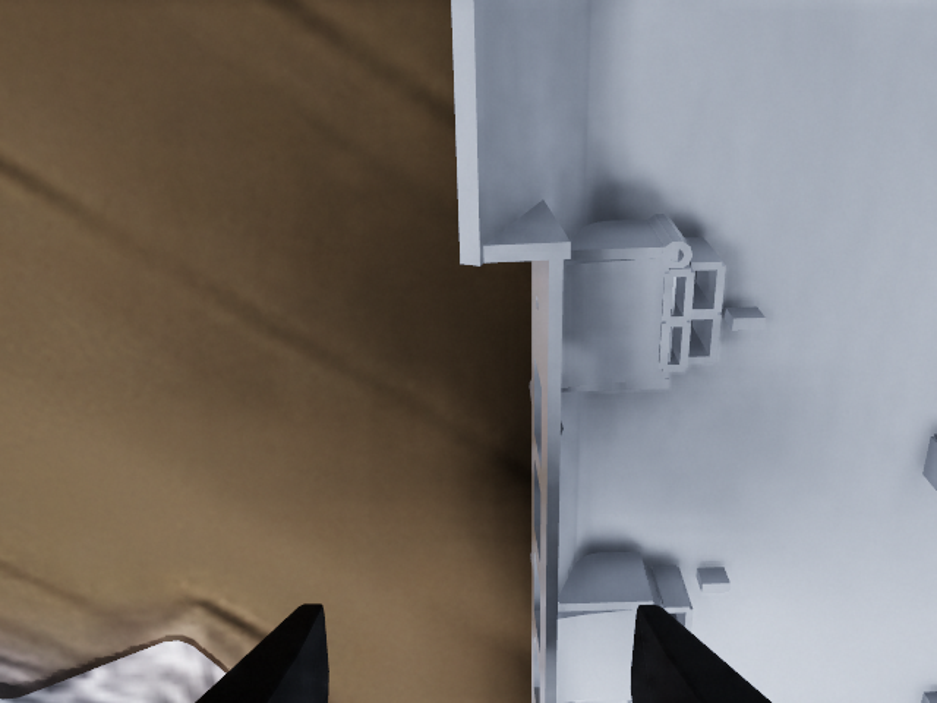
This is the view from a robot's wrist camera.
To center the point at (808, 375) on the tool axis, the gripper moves 5.5cm right and 2.1cm up.
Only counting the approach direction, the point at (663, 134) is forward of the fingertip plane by 3.9cm.
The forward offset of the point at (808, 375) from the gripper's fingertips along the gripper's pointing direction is 4.0cm.
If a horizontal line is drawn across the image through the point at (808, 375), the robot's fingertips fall below it.
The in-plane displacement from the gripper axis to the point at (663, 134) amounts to 2.7cm right and 6.0cm up.
